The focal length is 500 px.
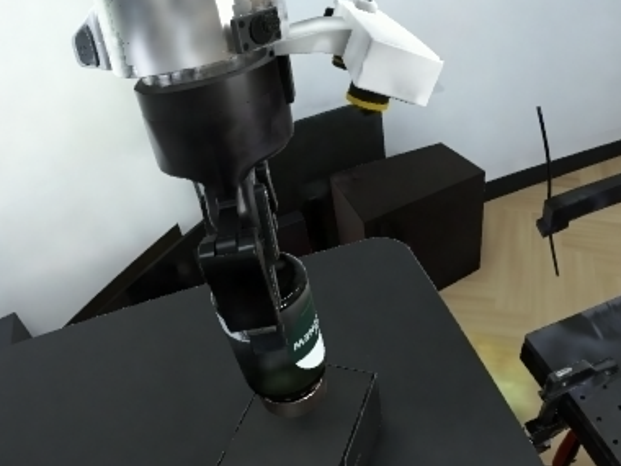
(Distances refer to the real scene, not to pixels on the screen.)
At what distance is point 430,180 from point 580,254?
716 millimetres

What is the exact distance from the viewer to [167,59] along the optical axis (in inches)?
7.62

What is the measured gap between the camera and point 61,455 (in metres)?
0.484

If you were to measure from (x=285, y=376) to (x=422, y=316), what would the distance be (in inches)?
11.30

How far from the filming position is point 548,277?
161.3 centimetres

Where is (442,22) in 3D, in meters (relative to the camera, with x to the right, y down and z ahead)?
(0.422, -0.721, 1.550)

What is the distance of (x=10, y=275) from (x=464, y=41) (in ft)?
5.565

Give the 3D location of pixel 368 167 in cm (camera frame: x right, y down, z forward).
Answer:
(18.3, -21.1, 158.9)

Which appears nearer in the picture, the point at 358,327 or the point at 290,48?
the point at 290,48

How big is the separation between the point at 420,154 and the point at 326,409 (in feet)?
4.386

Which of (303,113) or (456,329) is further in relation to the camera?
(303,113)

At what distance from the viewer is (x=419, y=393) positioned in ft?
1.582

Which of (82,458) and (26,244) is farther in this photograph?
(26,244)

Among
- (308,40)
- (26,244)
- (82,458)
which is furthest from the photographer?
(26,244)

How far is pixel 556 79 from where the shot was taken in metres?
1.845

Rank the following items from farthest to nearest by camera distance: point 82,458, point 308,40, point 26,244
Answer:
1. point 26,244
2. point 82,458
3. point 308,40

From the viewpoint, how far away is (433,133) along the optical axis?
1.771 metres

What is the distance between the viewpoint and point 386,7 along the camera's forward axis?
1.461 m

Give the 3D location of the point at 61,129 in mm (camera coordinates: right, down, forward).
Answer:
(-703, -308, 1288)

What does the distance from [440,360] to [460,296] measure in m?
1.156

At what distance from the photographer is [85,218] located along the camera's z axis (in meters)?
1.442

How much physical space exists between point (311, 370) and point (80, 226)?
1328 millimetres

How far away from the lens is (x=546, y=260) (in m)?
1.683
